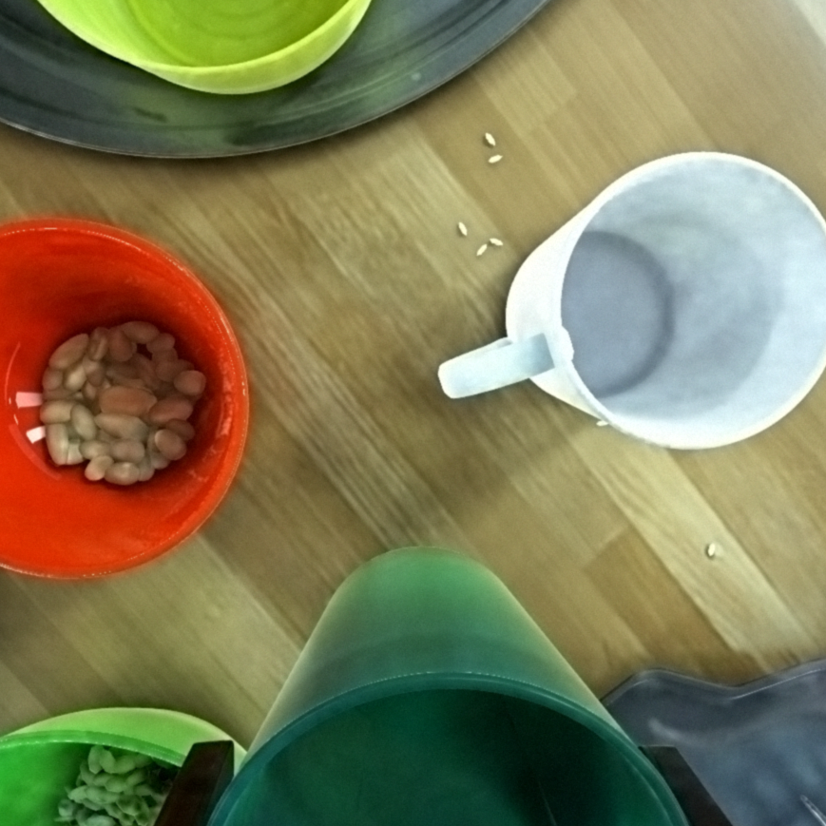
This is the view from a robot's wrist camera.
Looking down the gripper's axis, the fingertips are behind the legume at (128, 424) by 110 millimeters.
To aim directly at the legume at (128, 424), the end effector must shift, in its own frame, up.
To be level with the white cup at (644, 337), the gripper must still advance 121 millimeters.
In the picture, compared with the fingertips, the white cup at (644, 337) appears higher.
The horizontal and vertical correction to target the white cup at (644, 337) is 87 millimeters to the right and 84 millimeters up.
